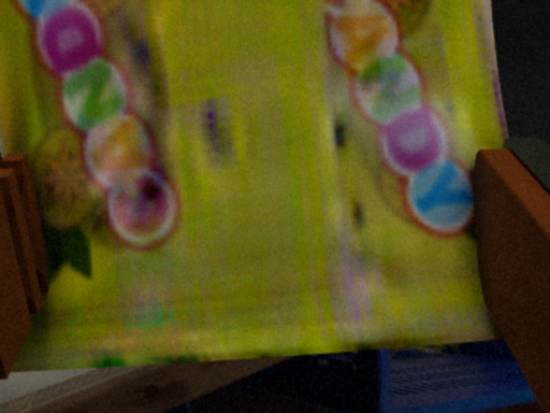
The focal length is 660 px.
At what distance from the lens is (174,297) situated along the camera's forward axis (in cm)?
7.3

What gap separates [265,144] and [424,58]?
20 mm

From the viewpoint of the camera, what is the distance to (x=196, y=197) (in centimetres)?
7.1

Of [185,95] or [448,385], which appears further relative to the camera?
[448,385]

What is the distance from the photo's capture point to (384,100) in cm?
7.1

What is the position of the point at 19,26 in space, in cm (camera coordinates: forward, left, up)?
(7.1, 2.8, 1.9)

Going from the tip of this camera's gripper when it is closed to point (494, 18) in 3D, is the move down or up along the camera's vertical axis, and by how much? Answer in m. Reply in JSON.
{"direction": "up", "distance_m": 0.049}

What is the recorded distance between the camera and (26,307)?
0.219ft

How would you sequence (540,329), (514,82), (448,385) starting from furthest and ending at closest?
(448,385), (514,82), (540,329)

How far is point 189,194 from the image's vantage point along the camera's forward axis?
0.07 metres

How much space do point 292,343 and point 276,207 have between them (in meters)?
0.01

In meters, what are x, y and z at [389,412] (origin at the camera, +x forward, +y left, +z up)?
(0.701, -0.122, -0.219)

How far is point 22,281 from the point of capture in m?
0.07

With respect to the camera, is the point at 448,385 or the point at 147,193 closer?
the point at 147,193

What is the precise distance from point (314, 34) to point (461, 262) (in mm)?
29

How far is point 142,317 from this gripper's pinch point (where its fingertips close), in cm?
1.7

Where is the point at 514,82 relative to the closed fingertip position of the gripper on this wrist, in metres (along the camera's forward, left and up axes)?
(0.119, -0.072, 0.037)

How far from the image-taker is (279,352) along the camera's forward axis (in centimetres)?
7.0

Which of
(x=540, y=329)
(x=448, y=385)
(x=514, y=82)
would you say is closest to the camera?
(x=540, y=329)

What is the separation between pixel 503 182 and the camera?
0.06 meters

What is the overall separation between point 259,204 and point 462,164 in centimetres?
2.2

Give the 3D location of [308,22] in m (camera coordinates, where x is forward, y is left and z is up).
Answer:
(0.070, -0.004, 0.020)

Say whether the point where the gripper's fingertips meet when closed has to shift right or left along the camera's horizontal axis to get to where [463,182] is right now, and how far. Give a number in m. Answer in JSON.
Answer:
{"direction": "right", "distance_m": 0.022}

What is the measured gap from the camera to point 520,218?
5.9 centimetres

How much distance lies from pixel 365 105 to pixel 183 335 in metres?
0.03

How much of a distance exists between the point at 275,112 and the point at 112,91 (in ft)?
0.06

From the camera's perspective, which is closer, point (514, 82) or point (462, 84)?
point (462, 84)
